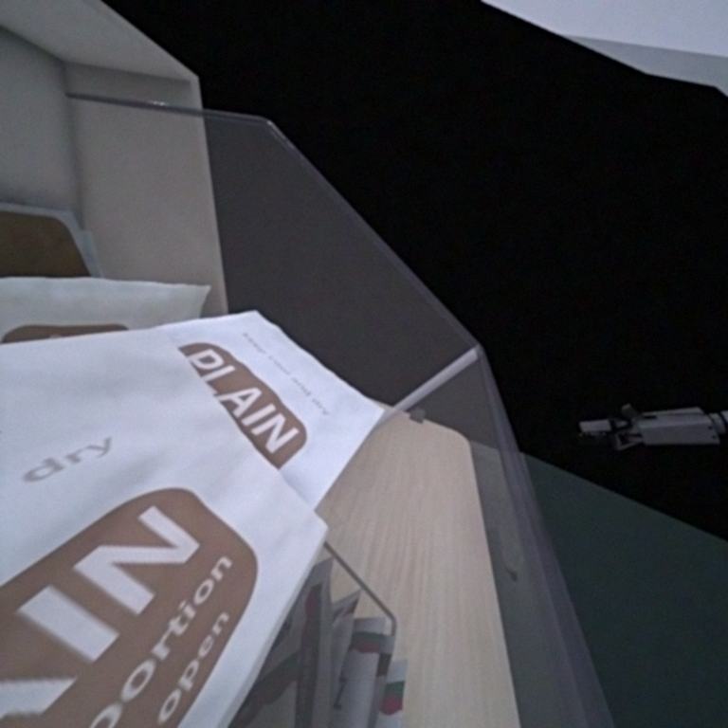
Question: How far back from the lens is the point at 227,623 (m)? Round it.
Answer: approx. 0.03 metres

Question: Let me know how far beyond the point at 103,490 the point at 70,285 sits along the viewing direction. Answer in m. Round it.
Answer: approx. 0.04 metres

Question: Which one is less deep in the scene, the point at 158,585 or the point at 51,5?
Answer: the point at 158,585

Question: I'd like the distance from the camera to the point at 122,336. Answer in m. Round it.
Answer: approx. 0.04 metres

